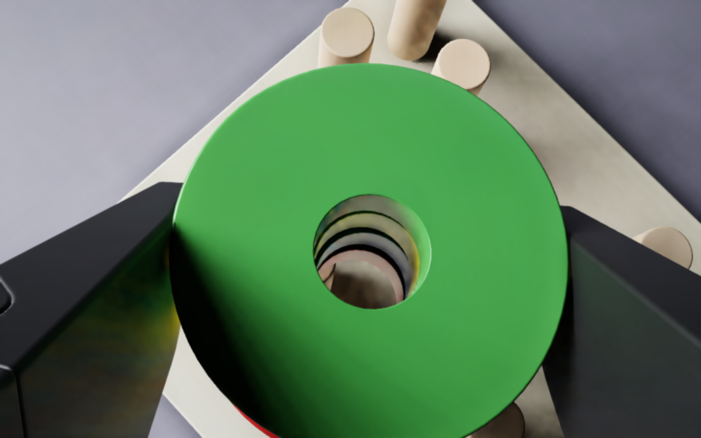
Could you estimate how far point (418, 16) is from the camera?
0.164m

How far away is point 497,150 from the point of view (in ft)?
0.316

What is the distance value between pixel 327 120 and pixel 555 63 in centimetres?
12.0

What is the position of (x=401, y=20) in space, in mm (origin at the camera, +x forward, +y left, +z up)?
(170, -10, 40)

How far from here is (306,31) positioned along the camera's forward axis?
0.200 meters

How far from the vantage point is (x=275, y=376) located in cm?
8.9

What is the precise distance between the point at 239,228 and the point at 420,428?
0.029 m

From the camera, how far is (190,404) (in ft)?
0.557

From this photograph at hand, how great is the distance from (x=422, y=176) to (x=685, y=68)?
0.439ft

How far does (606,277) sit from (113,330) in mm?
49

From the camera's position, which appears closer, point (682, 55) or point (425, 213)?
point (425, 213)

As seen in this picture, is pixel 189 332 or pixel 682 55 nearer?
pixel 189 332

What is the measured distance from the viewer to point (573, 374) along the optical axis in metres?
0.094

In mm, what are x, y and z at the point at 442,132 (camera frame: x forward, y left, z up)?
(96, -11, 10)

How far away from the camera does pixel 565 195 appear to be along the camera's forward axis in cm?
18.2

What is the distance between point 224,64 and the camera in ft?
0.646

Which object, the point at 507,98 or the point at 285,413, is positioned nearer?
the point at 285,413

